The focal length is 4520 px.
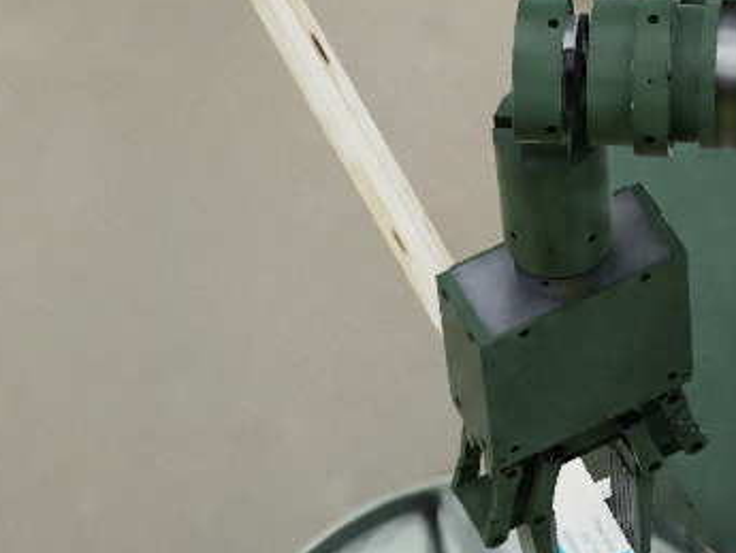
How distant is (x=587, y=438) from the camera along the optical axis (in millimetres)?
1865

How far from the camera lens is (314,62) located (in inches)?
81.33

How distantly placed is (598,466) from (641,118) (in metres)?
0.676

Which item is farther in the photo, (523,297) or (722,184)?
(722,184)

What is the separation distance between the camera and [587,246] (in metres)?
1.736

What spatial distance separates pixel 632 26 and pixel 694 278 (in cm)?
58.3

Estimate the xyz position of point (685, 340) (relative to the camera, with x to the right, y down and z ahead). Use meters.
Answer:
(0.128, 0.026, 1.825)

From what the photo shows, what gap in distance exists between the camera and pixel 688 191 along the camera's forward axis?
2238 millimetres

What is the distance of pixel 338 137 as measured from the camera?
204.8 cm

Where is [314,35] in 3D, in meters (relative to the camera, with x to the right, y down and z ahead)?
(-0.024, -0.111, 2.072)

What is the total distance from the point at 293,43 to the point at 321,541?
0.232 metres

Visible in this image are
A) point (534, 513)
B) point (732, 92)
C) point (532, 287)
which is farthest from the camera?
point (534, 513)

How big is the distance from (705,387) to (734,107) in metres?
0.565

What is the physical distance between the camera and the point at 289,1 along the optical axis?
6.827 feet

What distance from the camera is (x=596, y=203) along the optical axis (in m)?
1.719

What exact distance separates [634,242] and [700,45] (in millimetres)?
159

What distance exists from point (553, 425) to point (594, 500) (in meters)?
0.141

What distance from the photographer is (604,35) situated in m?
1.644

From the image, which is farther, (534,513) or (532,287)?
(534,513)

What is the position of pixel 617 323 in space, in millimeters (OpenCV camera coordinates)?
(99, 19, 1792)

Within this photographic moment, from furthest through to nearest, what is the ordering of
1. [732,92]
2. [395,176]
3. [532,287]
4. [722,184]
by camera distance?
[722,184] > [395,176] > [532,287] > [732,92]

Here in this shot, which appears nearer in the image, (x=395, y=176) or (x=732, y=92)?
(x=732, y=92)

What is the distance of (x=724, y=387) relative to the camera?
219.0 centimetres
